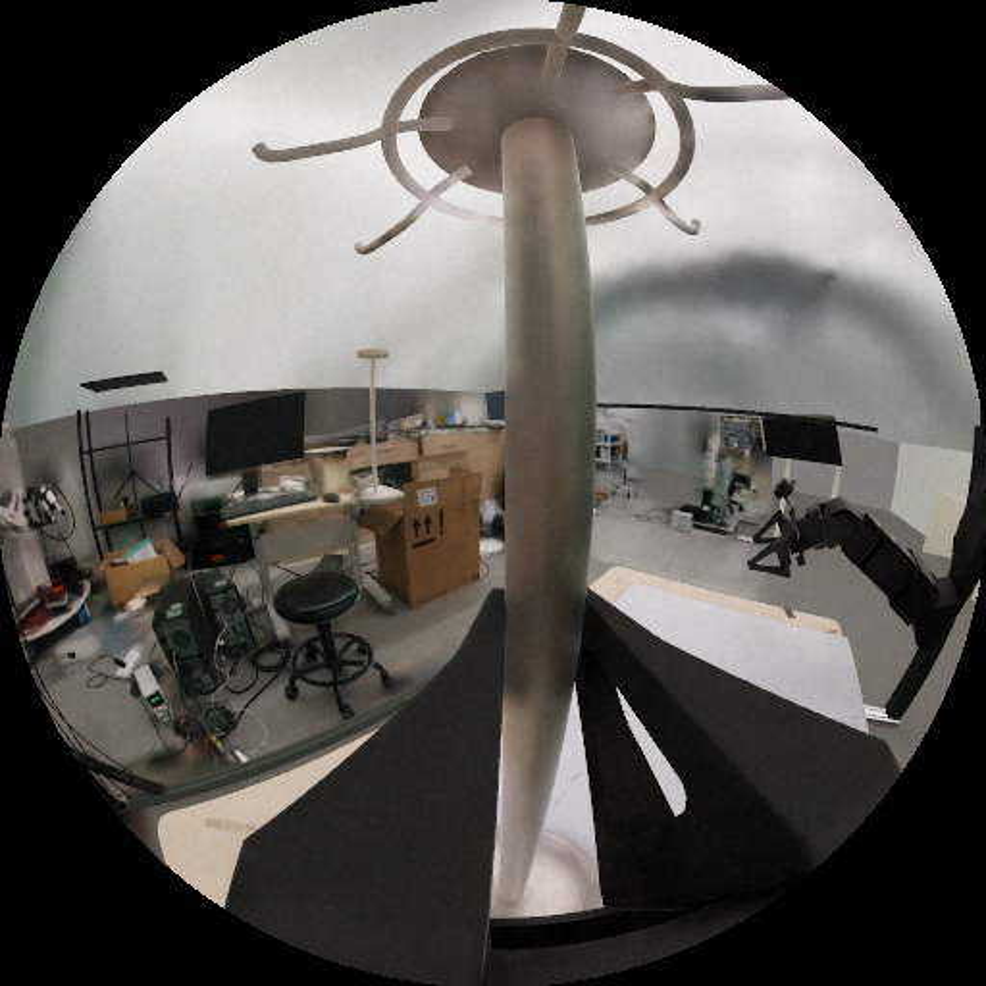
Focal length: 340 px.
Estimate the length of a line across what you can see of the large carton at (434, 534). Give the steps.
True span ≈ 65.6 cm
Edge pixels: (375, 559), (479, 517)
Span in pixels = sqrt((479 - 375)^2 + (559 - 517)^2) = 112 px
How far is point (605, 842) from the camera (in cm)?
4.0
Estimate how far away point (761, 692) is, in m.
0.029
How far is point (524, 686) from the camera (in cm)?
6.8
